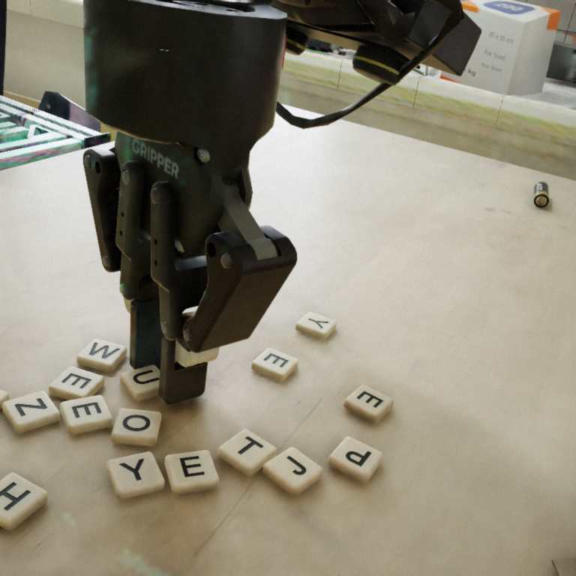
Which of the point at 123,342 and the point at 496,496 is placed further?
the point at 123,342

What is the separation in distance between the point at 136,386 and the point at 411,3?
0.666 feet

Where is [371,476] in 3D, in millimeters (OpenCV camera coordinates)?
(36, 82, 293)

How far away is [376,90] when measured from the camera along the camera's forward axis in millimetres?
289

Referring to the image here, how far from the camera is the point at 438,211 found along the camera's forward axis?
613 millimetres

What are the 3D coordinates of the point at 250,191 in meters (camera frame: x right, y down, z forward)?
(-0.014, -0.037, 0.258)

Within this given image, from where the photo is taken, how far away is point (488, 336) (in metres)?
0.420

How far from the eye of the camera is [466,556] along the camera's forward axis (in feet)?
0.856

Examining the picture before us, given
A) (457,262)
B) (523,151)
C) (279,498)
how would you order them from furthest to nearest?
(523,151) → (457,262) → (279,498)

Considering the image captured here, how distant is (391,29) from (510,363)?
22.1 centimetres

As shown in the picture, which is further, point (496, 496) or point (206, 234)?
point (496, 496)

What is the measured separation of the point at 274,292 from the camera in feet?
0.863

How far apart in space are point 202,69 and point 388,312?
9.36 inches

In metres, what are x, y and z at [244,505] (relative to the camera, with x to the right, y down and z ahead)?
(-0.017, 0.086, 0.268)

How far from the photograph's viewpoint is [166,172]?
0.269 m

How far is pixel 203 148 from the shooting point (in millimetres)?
243

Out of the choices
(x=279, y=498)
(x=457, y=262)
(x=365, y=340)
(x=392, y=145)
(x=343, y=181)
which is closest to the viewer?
(x=279, y=498)

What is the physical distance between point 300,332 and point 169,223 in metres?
0.145

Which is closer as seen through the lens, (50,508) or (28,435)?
(50,508)

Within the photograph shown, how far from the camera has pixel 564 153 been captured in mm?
1128

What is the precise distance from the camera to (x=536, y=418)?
1.146ft

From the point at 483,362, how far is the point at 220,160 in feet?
0.716

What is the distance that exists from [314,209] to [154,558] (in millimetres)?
378
